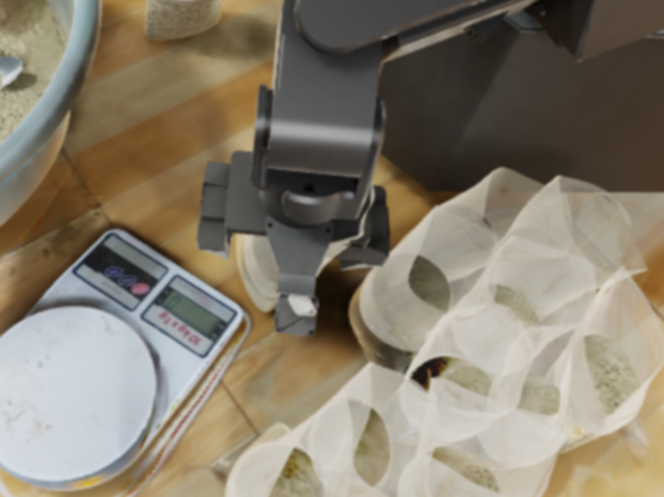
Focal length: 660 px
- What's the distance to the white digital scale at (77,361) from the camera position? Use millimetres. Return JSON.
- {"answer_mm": 514}
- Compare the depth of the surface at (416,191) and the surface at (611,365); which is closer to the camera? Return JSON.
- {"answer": "surface at (611,365)"}
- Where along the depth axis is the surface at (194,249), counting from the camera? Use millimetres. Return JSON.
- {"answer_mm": 619}
